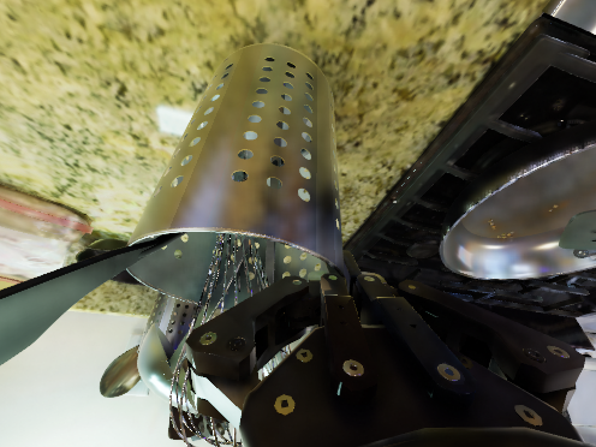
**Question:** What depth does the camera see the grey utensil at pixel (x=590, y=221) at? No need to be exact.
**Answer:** 31 centimetres

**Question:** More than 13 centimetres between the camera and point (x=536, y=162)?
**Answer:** yes

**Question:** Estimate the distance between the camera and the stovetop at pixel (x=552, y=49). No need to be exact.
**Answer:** 21 centimetres

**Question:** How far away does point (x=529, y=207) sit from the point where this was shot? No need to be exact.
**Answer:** 34 centimetres

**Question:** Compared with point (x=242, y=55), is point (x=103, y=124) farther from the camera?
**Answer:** yes

